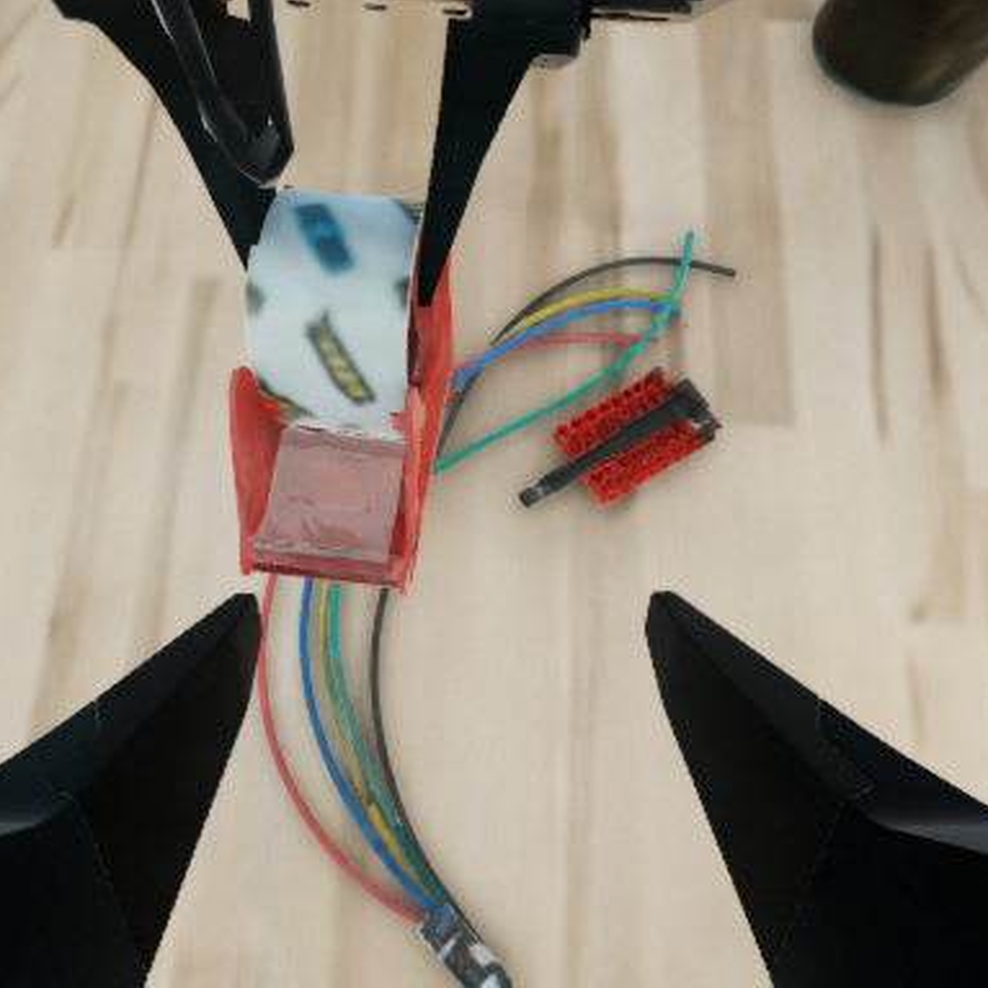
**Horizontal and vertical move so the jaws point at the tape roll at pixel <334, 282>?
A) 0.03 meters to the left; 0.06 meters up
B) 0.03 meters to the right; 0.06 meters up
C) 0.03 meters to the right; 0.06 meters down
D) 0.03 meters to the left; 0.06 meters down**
A

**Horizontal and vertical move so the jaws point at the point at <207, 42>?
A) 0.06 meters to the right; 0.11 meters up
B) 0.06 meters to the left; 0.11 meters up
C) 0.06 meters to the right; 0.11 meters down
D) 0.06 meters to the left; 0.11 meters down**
B

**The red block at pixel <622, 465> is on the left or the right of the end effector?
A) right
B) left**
A

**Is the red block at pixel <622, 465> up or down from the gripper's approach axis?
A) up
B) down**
B

